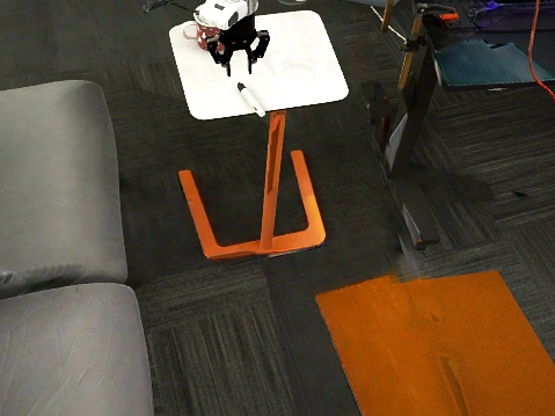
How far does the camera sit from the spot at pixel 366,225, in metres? 2.07 m
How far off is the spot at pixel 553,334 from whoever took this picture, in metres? 1.87 m
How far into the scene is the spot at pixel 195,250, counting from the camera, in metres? 1.99 m
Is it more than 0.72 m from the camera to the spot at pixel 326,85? yes
